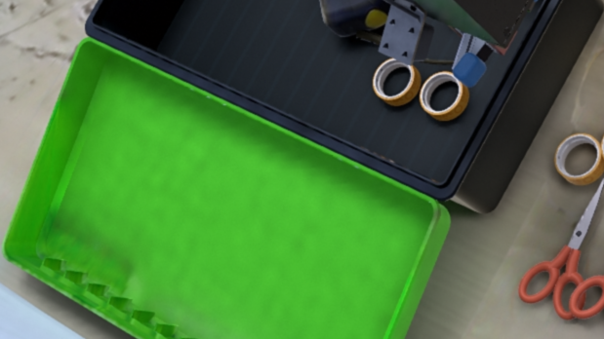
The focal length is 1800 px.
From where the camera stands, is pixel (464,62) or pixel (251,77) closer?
pixel (464,62)
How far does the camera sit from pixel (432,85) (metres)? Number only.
1.34
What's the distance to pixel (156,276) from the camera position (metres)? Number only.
1.40
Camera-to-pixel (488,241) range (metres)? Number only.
1.28
